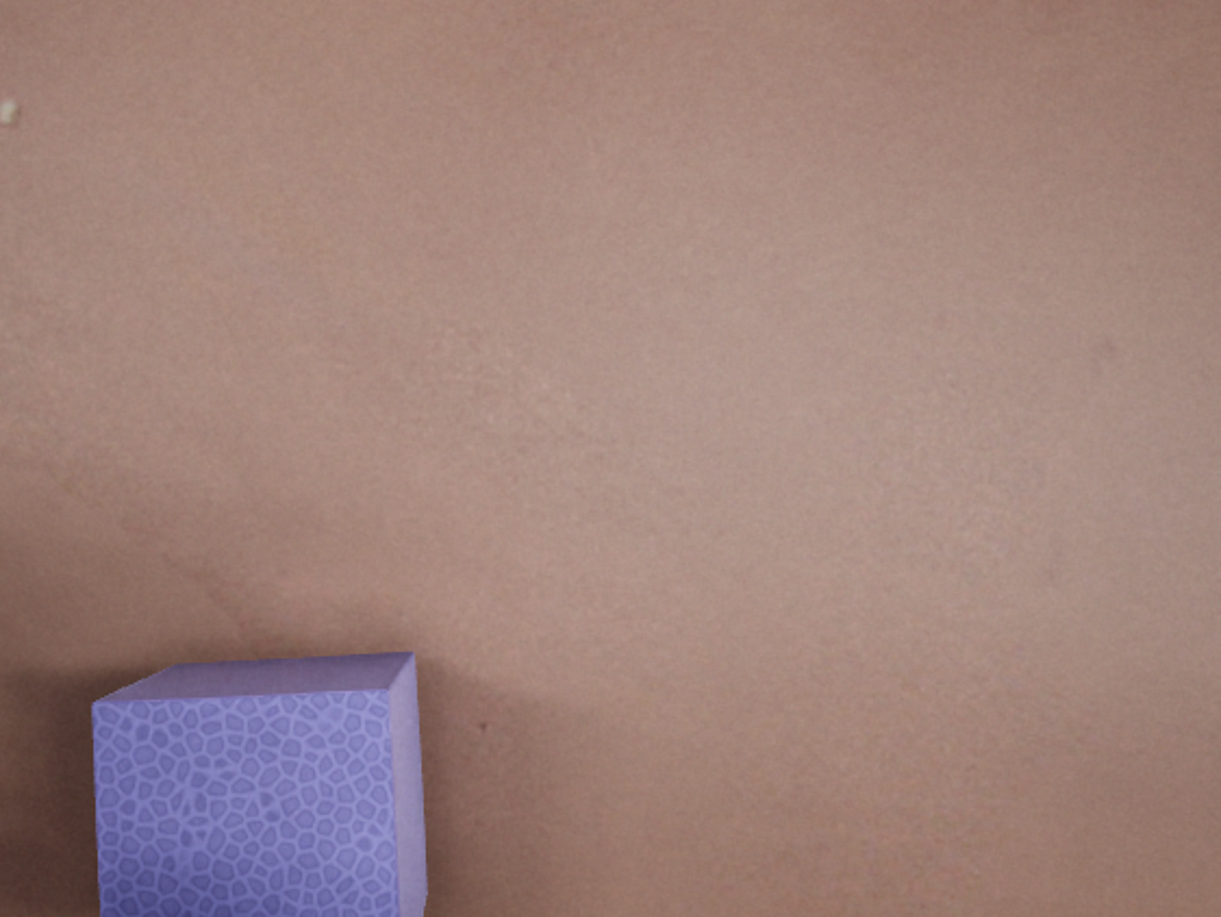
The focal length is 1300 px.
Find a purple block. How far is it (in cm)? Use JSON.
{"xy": [307, 831], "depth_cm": 26.0}
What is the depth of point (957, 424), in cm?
32.3
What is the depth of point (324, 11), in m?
0.324
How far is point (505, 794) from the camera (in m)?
0.320
